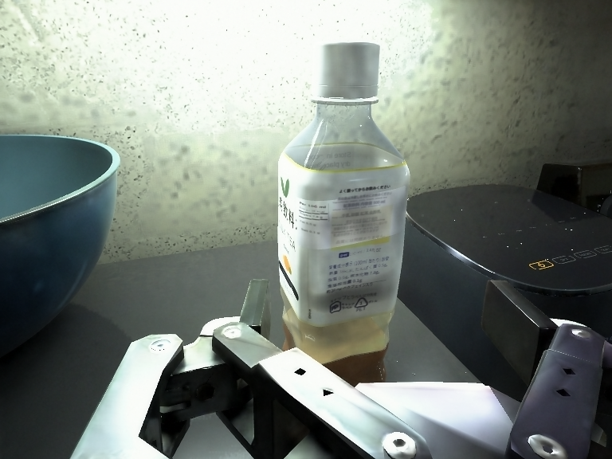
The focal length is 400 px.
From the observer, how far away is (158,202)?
1.568 feet

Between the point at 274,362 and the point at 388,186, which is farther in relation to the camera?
the point at 388,186

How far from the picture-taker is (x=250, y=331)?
4.37 inches

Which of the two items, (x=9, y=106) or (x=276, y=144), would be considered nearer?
(x=9, y=106)

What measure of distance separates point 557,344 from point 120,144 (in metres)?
0.448

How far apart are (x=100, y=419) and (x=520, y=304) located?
127 millimetres

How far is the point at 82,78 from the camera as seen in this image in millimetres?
402

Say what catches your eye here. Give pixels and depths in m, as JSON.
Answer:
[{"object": "bottle", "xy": [346, 224], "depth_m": 0.183}]

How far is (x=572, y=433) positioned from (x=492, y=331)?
0.081 metres

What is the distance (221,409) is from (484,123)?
61.0cm

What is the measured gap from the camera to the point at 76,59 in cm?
39.4

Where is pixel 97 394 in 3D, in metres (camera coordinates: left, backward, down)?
(0.139, -0.265, 0.111)

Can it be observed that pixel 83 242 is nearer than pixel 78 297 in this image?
Yes

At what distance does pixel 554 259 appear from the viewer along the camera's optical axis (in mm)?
415

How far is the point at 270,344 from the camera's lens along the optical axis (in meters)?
0.105

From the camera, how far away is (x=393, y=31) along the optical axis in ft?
1.625

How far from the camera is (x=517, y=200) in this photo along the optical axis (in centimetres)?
55.7

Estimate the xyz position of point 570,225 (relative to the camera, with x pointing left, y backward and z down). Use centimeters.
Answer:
(-32.7, -48.9, -0.4)
